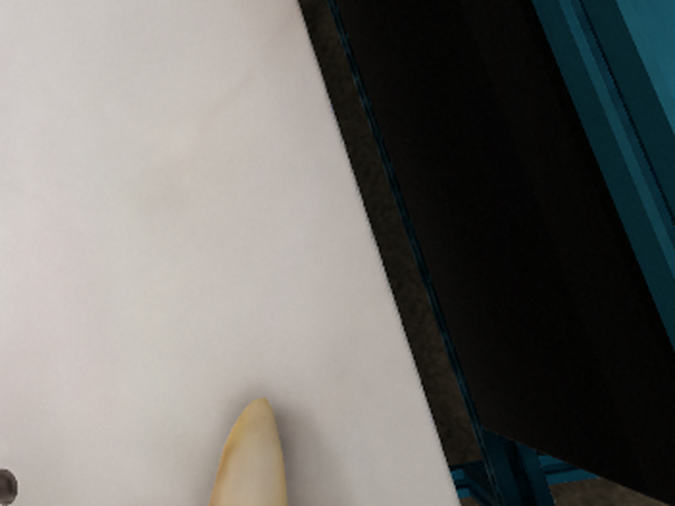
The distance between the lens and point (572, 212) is 25.7 cm.
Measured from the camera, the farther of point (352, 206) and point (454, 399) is point (454, 399).
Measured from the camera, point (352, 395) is 16.7 cm away.
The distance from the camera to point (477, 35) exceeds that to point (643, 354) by 7.9 cm.
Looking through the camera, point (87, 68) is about 21.3 cm away.
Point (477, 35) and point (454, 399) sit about 69.3 cm from each other.
